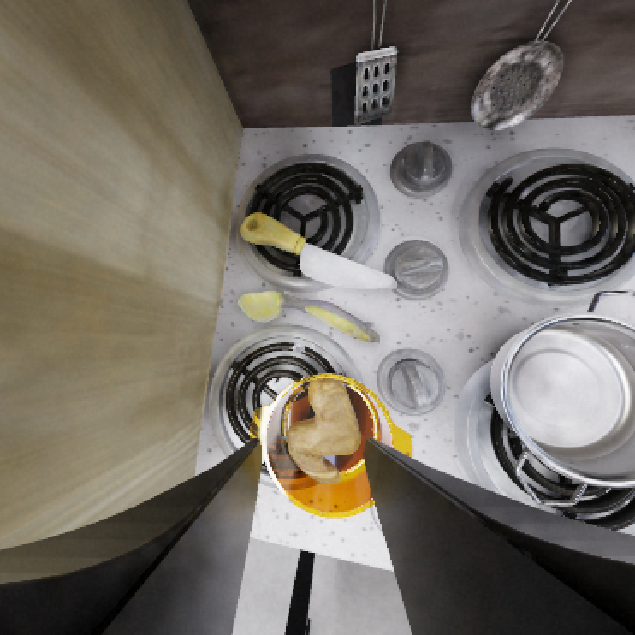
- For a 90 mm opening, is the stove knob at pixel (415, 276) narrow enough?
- yes
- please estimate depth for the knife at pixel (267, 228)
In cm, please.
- That's 22.0 cm.
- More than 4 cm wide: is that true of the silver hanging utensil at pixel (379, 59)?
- no
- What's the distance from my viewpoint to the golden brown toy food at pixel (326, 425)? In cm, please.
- The depth is 18.5 cm.
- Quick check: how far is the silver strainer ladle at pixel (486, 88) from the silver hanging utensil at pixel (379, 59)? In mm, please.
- 85 mm
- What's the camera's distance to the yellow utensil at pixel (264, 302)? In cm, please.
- The camera is 24.3 cm from the yellow utensil at pixel (264, 302).
